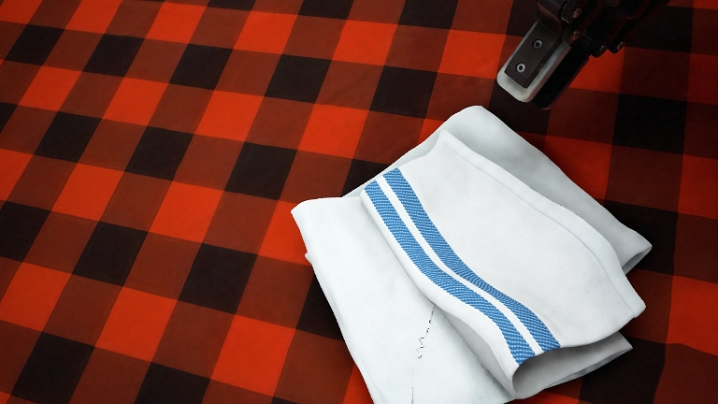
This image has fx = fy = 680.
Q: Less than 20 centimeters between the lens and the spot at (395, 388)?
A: No.
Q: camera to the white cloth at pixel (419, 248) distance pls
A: 36.5 centimeters.
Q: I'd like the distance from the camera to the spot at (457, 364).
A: 34.3 centimeters.
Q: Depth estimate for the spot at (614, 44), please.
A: 37.7 centimeters.
